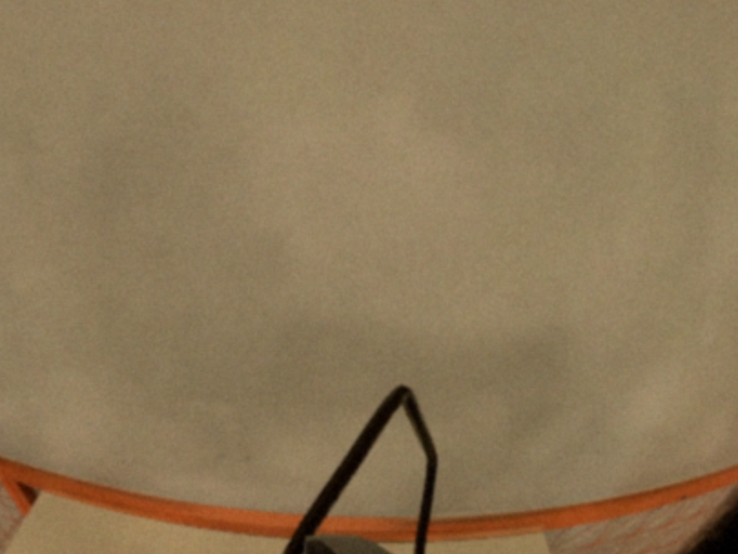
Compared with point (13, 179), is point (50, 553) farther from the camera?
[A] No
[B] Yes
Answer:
[B]
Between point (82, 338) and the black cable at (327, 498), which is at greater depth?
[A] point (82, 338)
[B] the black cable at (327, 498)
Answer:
[A]
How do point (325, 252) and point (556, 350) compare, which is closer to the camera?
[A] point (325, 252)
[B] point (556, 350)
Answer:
[A]
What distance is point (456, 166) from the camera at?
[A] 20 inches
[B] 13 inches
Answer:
[B]
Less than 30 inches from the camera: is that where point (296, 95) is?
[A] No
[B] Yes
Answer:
[B]
